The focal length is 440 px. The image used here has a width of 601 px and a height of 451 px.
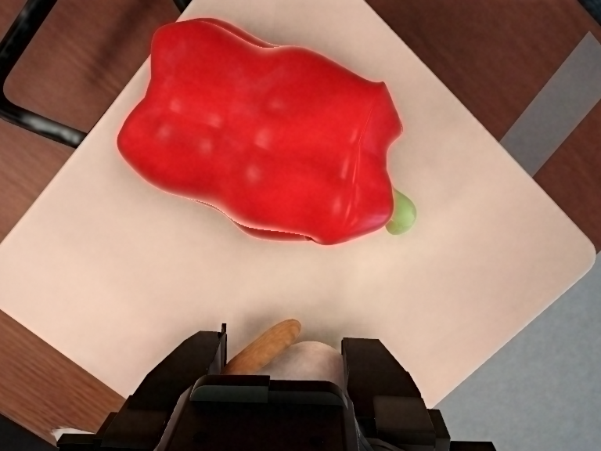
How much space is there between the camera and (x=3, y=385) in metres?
0.277

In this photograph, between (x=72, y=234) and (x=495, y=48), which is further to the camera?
(x=495, y=48)

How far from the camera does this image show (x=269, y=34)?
127 millimetres

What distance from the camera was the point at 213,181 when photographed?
0.100 meters

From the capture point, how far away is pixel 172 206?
140mm

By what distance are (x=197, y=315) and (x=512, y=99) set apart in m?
0.191

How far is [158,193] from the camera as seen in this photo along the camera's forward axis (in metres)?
0.139

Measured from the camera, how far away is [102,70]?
227 mm

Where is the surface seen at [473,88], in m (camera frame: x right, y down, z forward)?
(0.089, -0.071, 0.229)

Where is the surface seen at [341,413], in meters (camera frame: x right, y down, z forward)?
(0.006, 0.028, 0.067)

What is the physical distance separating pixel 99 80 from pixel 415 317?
19.3cm

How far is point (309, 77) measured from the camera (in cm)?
9.0

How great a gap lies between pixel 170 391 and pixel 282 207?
5.2 cm

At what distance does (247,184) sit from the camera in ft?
0.308

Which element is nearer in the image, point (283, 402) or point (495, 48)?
point (283, 402)

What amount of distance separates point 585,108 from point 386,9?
116 mm
